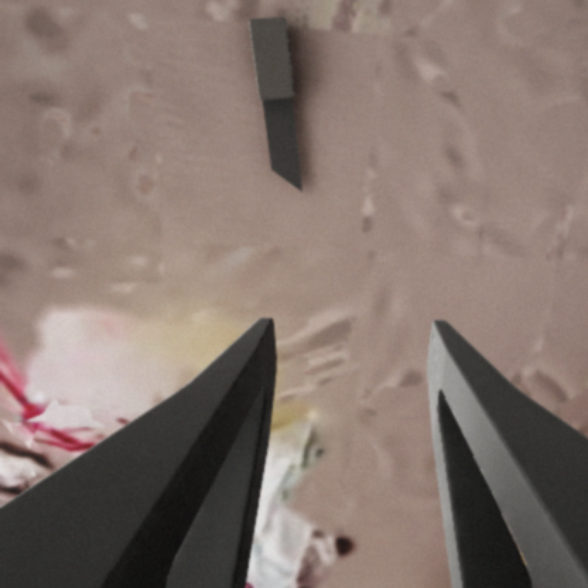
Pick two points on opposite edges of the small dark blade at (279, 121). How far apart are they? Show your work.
True size ≈ 6.4 cm
Endpoints: (267, 18), (287, 180)
Size in pixels = √((287 − 267)² + (180 − 18)²) = 163 px
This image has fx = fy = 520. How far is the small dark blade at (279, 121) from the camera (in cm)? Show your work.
Depth = focal length × true size / size in pixels = 520 × 6.4 / 163 = 20.4 cm
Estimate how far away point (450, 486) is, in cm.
9.3
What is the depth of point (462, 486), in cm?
9.3
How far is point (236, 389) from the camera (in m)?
0.079
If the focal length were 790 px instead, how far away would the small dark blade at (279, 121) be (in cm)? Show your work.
Depth = focal length × true size / size in pixels = 790 × 6.4 / 163 = 31.0 cm
